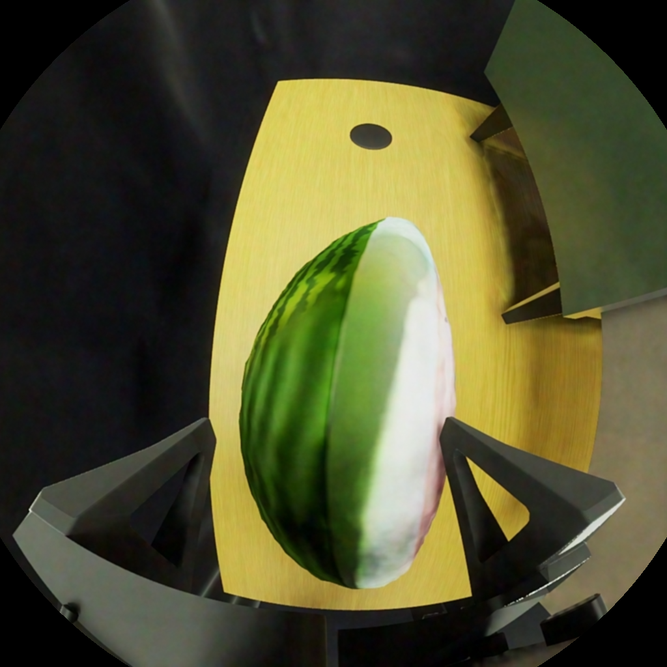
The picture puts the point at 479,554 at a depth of 0.063 meters.
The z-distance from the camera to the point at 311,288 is 0.149 meters.
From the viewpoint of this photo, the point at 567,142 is 0.110 meters away.
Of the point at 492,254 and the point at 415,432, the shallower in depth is the point at 415,432.
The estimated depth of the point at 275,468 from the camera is 0.119 meters.
